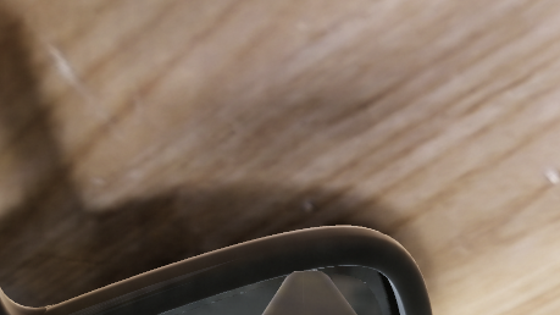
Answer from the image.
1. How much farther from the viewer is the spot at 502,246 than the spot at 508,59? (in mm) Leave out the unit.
33
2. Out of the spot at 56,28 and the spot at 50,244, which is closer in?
spot at 56,28
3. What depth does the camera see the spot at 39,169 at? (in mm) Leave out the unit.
192
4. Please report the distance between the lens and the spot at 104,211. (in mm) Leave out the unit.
200
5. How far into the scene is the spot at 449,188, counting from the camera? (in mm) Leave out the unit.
195
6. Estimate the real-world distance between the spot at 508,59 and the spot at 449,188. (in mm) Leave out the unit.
34
